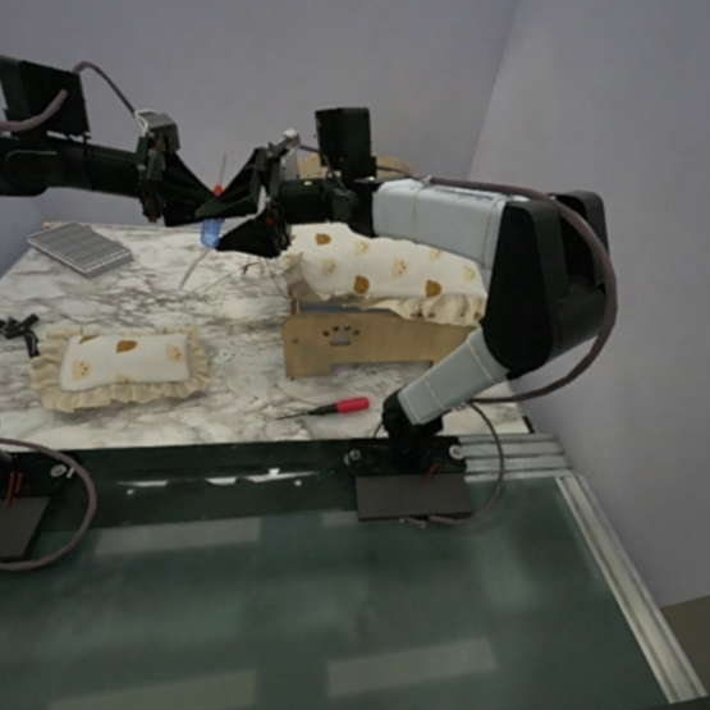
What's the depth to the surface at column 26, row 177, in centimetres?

41.6

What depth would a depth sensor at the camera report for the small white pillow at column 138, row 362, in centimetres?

63.2

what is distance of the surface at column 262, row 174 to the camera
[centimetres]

46.5

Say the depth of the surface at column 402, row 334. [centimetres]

66.3

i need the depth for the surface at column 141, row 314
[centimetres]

80.2

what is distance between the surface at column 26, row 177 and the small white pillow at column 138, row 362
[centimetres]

30.2

